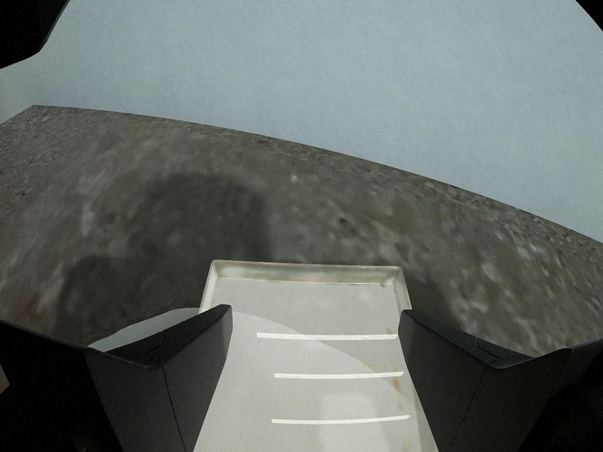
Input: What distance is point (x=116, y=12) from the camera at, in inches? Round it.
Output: About 9 in.
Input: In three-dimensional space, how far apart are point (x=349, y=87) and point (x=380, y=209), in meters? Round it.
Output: About 0.09 m.
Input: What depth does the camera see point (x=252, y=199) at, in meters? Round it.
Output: About 0.19 m.
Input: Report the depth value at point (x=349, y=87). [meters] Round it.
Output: About 0.20 m.
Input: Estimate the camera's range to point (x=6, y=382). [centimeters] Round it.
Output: About 8 cm.
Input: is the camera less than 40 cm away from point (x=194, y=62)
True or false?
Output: True.
